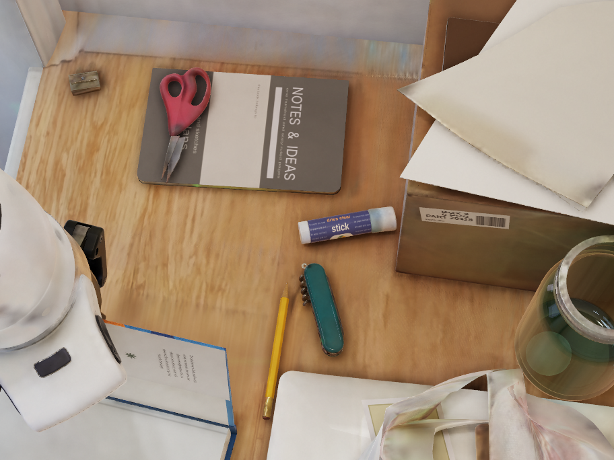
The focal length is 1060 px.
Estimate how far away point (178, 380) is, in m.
0.868
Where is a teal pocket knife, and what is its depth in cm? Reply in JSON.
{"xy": [312, 276], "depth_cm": 100.4}
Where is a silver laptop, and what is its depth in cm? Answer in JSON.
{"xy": [330, 421], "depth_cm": 95.1}
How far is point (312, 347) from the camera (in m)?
0.994
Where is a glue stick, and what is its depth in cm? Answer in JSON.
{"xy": [384, 218], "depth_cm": 101.5}
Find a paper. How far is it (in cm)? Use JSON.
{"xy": [527, 77], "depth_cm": 87.3}
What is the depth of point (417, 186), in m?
0.861
